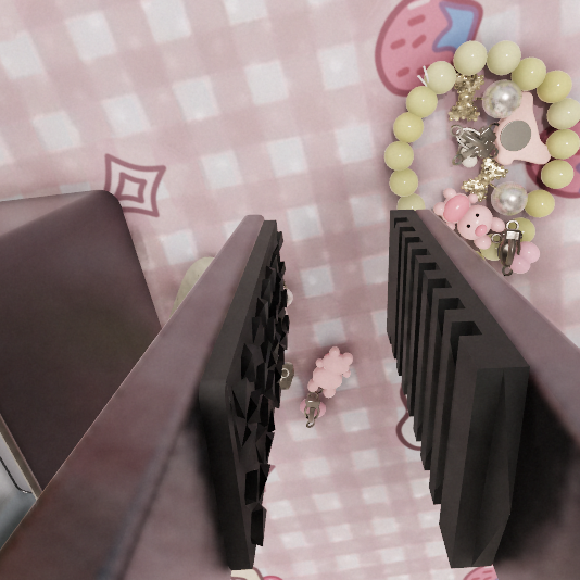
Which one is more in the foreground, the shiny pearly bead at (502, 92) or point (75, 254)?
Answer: the shiny pearly bead at (502, 92)
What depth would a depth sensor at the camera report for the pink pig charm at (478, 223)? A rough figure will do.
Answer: 12 cm
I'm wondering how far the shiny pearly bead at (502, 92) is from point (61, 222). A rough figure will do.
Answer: 13 cm
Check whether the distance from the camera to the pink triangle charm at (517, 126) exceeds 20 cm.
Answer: no
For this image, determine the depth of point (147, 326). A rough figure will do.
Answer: 16 cm
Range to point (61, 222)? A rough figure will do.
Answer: 12 cm
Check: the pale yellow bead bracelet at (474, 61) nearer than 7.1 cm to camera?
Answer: no
